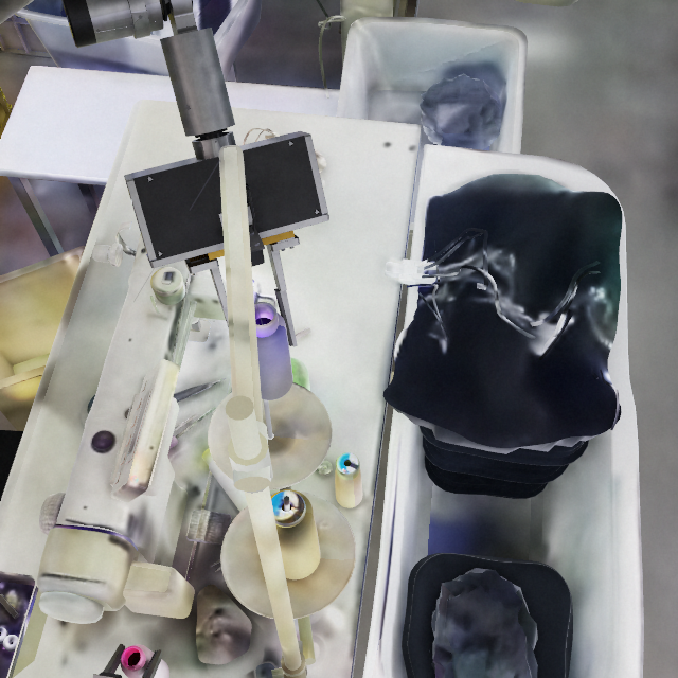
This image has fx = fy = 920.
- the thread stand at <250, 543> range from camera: 0.92 metres
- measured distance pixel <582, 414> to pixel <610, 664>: 0.33 metres
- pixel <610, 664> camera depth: 1.18 metres
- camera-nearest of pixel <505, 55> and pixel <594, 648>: Pixel <594, 648>
